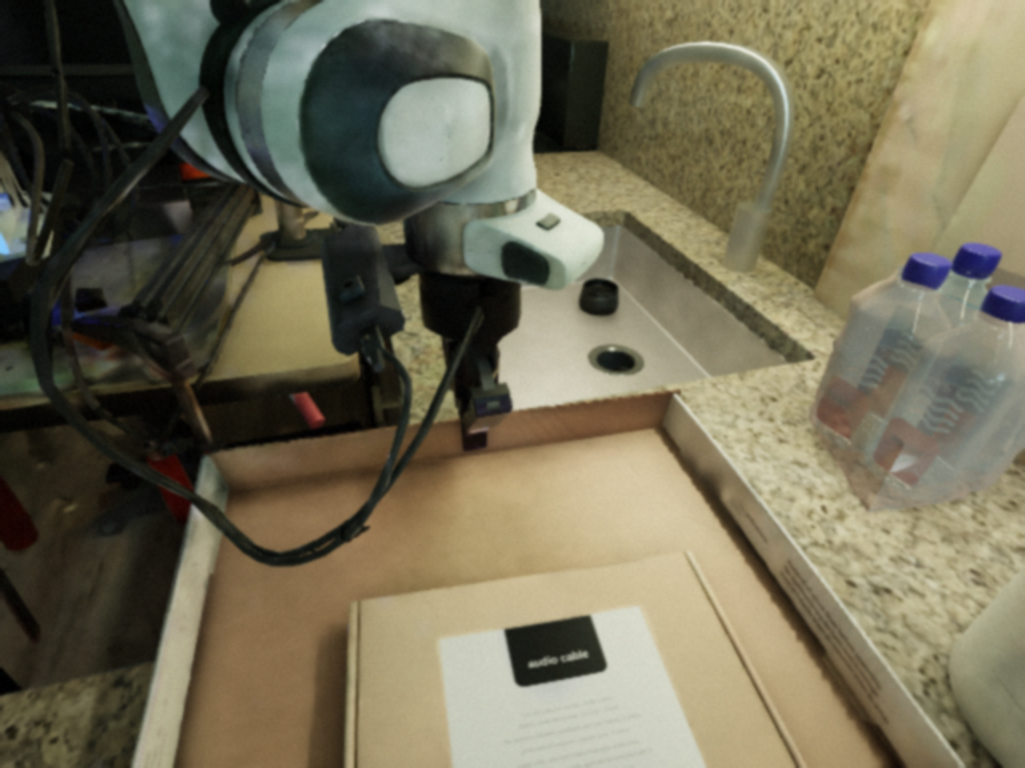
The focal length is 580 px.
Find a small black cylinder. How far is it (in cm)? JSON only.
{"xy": [598, 300], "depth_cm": 101.1}
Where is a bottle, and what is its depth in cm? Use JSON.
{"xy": [1011, 301], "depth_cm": 40.9}
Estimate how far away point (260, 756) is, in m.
0.317
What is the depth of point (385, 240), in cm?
91.1
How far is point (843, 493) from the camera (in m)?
0.501
